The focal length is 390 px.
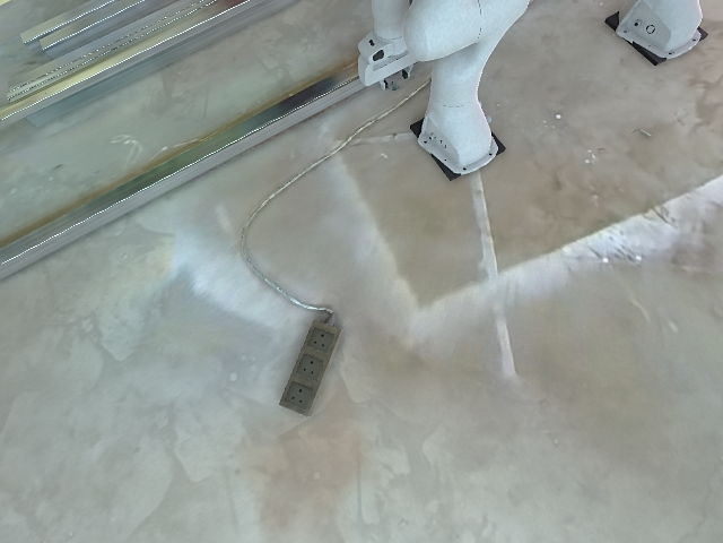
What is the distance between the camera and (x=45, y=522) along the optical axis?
0.863 metres

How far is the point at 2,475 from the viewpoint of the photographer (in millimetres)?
906

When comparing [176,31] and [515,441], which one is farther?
[176,31]

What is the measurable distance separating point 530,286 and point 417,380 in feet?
1.135

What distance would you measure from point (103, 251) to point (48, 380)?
351 millimetres

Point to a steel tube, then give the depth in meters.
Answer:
[223, 32], 1.260 meters

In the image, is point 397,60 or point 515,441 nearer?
point 515,441

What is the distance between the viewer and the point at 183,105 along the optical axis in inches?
47.37

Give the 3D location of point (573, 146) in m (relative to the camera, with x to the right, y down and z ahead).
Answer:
(0.556, -0.328, 1.013)

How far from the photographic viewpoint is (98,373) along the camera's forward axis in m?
0.959

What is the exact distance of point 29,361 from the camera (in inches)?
38.95

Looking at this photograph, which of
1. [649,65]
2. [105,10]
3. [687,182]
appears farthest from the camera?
[105,10]

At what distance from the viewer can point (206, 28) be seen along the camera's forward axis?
4.009ft

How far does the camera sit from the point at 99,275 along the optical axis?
1.046 metres

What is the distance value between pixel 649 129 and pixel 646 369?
0.620m

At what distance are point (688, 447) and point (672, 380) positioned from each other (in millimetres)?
129

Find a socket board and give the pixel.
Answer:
(302, 375)

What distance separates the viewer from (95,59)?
123.9 centimetres

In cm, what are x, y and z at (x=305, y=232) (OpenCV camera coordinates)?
(-14.8, -10.3, 101.9)
